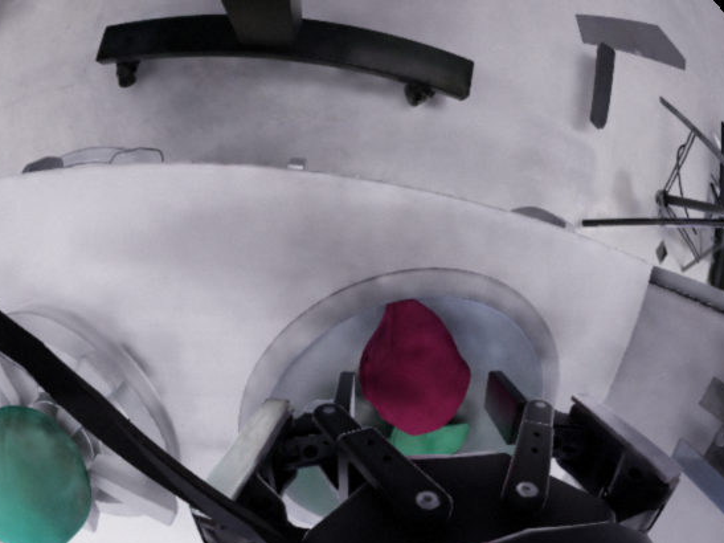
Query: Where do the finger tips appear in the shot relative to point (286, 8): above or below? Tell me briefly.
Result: The finger tips appear below point (286, 8) in the shot.
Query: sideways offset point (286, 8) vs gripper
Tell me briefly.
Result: 0.12 metres left.
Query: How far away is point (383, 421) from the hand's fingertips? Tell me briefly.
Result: About 0.06 metres straight-line.
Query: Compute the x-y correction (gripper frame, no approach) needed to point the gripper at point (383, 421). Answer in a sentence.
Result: It's 0.02 metres left and 0.05 metres down in the gripper's frame.
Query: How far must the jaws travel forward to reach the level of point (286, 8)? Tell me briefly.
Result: 0.16 metres forward.
